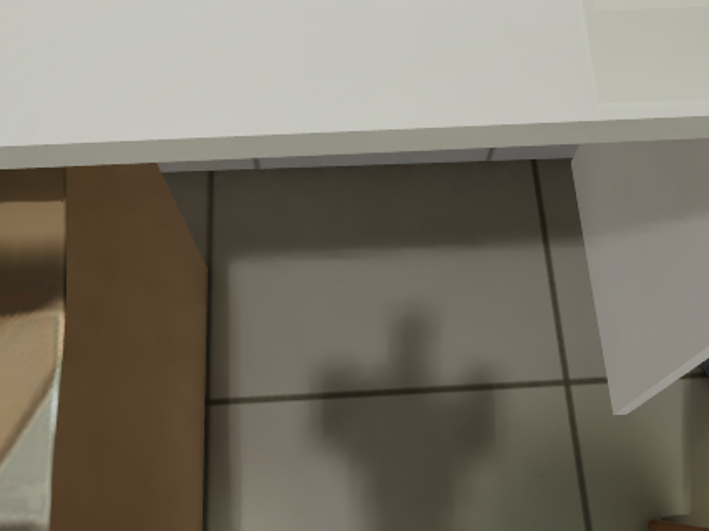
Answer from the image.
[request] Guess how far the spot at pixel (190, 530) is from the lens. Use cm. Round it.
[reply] The camera is 93 cm from the spot at pixel (190, 530).
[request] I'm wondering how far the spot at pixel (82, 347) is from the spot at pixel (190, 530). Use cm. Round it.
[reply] Roughly 42 cm.
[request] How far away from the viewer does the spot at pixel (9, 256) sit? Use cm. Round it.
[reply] About 43 cm from the camera.
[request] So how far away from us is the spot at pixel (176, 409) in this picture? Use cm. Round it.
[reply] Roughly 90 cm.
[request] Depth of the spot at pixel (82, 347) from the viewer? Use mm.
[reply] About 596 mm.
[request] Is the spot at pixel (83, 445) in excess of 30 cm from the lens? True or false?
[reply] true
